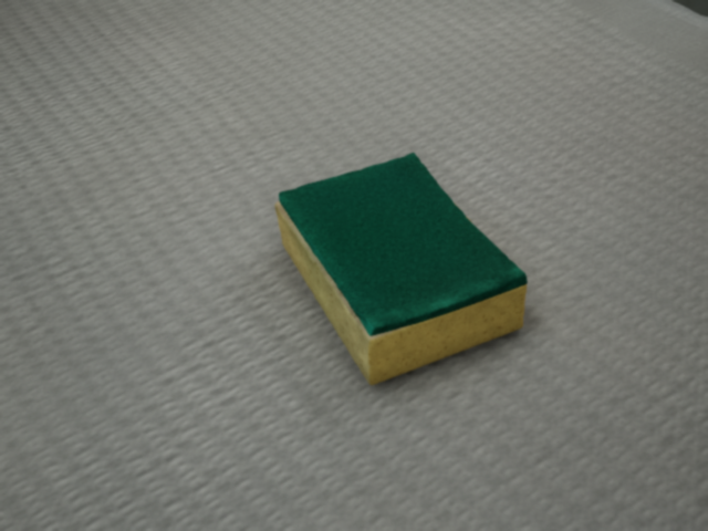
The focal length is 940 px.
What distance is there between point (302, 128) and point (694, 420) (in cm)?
24.5

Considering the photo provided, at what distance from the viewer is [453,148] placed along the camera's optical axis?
466 millimetres

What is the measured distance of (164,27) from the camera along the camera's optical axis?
572 mm

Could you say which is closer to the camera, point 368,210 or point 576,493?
point 576,493

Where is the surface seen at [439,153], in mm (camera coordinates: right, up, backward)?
(42, 56, -463)

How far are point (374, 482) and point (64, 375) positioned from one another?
0.13m

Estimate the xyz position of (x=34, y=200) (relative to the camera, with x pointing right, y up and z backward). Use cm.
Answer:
(-15.0, 3.0, -44.1)

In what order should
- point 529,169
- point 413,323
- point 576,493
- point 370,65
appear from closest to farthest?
point 576,493 → point 413,323 → point 529,169 → point 370,65

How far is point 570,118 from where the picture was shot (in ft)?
1.59

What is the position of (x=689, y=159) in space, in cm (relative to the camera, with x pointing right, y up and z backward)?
(16.3, 5.1, -45.5)

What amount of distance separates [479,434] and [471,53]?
27.7cm

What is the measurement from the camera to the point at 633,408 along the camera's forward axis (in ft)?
1.11

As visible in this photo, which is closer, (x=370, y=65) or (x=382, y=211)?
(x=382, y=211)

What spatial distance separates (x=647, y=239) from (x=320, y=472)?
0.609ft

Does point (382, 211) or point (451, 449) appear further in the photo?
point (382, 211)

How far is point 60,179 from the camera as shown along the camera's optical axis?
453 mm

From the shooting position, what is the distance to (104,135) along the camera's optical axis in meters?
0.48

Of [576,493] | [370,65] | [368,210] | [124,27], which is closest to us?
[576,493]

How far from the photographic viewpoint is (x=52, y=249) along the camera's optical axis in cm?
41.3

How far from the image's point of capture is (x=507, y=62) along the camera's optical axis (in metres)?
0.53

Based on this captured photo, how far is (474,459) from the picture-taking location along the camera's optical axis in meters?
0.32

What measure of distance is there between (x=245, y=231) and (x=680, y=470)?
0.682 feet

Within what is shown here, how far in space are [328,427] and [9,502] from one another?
0.11 m
